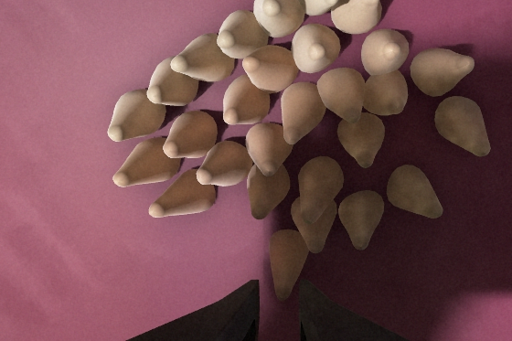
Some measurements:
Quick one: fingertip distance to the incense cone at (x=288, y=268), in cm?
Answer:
1 cm
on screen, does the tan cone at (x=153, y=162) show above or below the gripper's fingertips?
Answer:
above
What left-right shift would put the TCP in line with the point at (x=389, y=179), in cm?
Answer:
right: 5 cm
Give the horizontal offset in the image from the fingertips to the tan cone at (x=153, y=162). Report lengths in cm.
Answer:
left: 5 cm
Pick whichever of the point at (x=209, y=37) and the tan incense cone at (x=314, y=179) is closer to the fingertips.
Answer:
the tan incense cone at (x=314, y=179)
